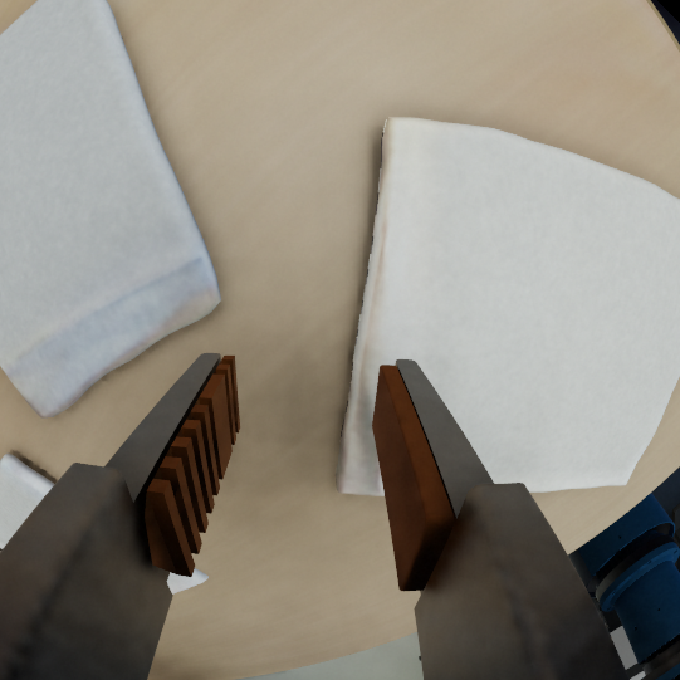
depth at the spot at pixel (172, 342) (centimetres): 12.7
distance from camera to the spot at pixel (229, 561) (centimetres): 17.3
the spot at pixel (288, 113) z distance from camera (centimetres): 10.2
